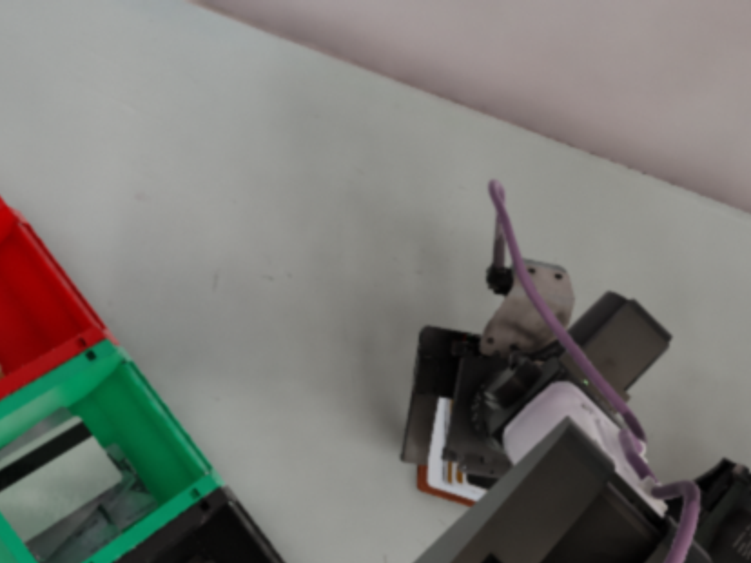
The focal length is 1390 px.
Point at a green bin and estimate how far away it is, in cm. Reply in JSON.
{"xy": [93, 398], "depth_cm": 97.5}
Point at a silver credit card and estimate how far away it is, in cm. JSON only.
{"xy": [20, 483], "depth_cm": 90.3}
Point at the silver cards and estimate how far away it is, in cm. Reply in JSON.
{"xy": [126, 503], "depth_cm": 94.8}
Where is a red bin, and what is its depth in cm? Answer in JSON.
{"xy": [22, 313], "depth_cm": 98.0}
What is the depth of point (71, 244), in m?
1.030
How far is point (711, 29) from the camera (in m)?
1.258
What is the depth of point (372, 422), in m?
1.094
